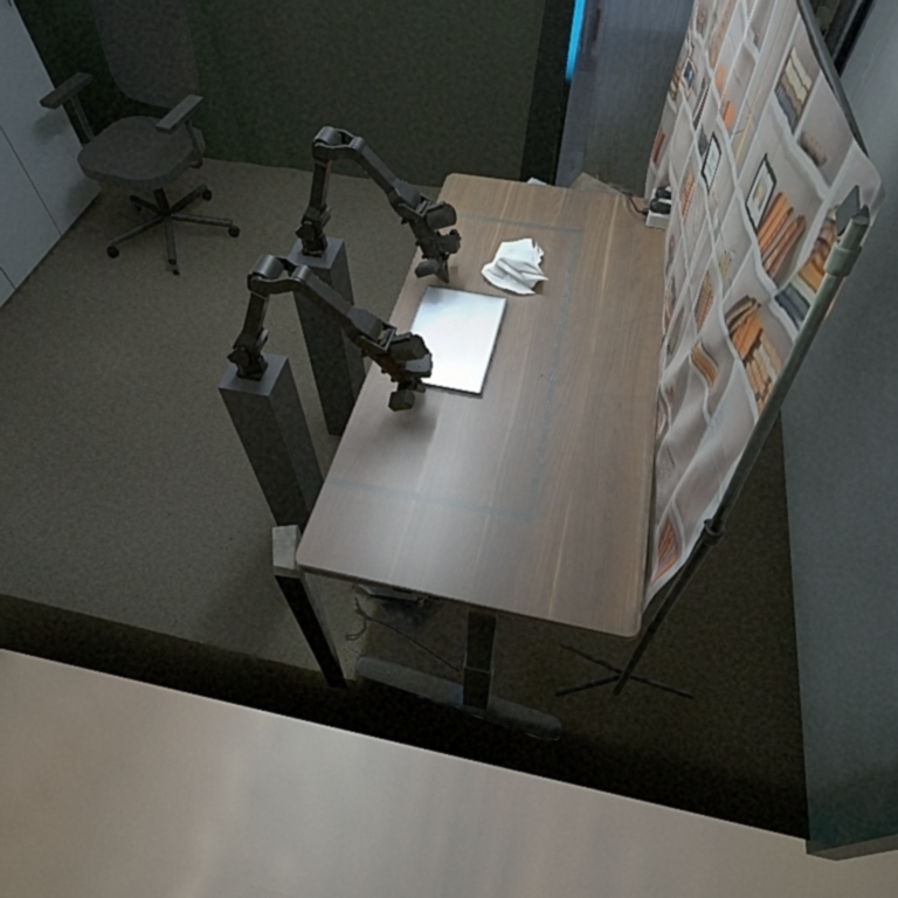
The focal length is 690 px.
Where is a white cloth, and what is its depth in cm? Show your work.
Position in the image: (510, 269)
Opposite edges: (481, 273), (537, 264)
Span in pixels = sqrt((537 - 481)**2 + (273 - 264)**2) = 57 px
Physical span ~ 16.4 cm
Distance = focal length * physical span / span in pixels = 690 * 16.4 / 57 = 198.5 cm
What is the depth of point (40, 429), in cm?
281.2
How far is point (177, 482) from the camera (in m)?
2.659
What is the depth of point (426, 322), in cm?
190.0
